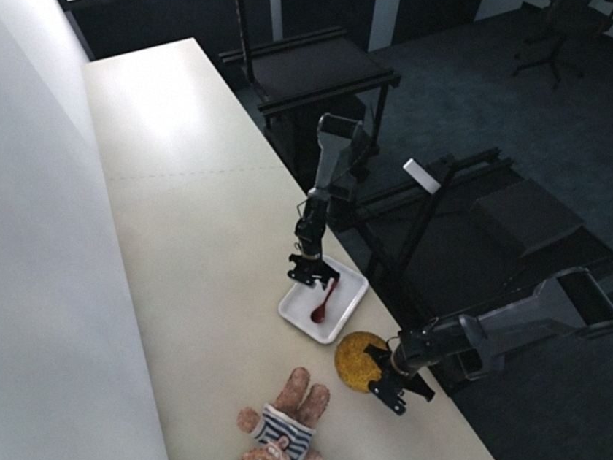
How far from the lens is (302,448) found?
68.9 centimetres

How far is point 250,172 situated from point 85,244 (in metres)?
0.690

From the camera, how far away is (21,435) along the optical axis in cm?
35.7

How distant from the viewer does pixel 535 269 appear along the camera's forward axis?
41.59 inches

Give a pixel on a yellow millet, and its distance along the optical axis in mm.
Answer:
(354, 372), 760 mm

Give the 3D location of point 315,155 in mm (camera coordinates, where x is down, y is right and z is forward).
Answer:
(-488, 58, 2128)

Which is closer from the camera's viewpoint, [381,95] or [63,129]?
[63,129]

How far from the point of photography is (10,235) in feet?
1.679

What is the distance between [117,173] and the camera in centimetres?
133.3

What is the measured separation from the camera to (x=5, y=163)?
0.599m

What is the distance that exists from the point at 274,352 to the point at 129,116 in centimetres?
140.7

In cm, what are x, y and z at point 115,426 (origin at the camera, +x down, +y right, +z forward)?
(37.3, -36.1, 56.2)

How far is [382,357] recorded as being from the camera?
26.87 inches

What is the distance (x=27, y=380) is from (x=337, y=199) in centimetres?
85.8

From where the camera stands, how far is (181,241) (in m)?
1.118

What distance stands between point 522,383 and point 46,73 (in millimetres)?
2421

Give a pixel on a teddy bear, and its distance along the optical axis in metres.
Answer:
[291, 439], 0.685 metres

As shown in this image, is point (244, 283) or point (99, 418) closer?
point (99, 418)

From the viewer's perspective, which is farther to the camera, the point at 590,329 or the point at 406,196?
the point at 406,196
